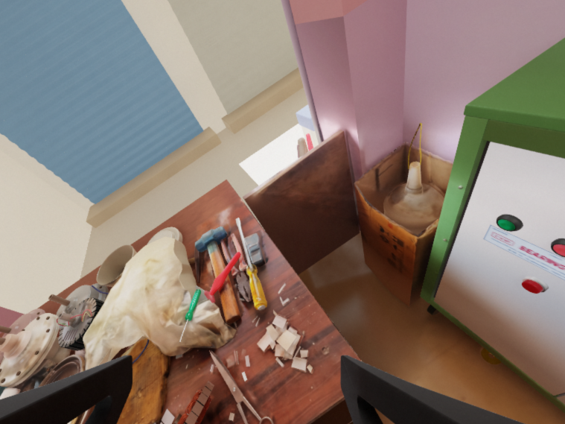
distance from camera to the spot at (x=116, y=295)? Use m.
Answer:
0.465
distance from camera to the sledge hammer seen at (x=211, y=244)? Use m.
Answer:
0.622
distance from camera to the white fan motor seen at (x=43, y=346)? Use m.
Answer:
0.476
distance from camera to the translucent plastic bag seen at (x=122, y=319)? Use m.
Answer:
0.443
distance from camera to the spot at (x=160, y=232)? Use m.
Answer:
0.726
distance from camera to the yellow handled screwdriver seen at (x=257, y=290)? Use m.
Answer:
0.497
